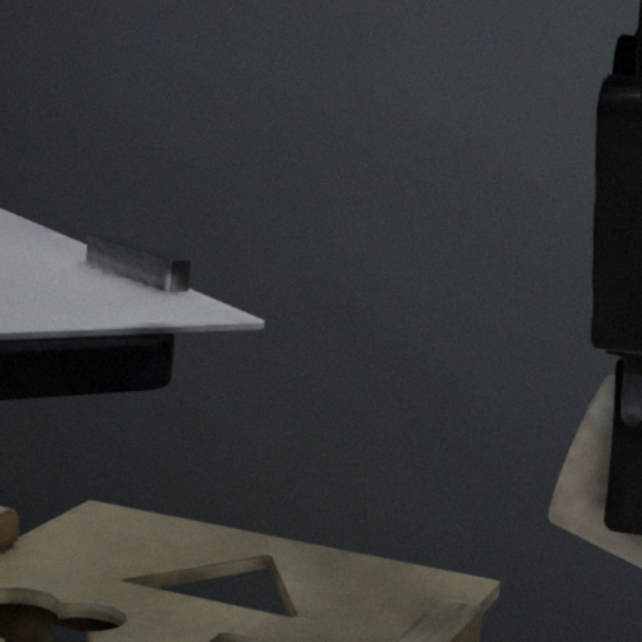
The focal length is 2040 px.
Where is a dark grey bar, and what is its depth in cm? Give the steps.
Location: (105, 253)
Edges: (132, 279), (143, 245)
Apparent size = √((143 - 132)² + (279 - 245)²) = 36 px
Real size ≈ 1.5 cm
Depth = focal length × real size / apparent size = 2040 × 1.5 / 36 = 85.0 cm
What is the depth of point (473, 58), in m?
1.542
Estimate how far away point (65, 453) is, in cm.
161.7
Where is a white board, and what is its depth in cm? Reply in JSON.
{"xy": [33, 304], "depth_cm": 75.5}
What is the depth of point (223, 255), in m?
1.580
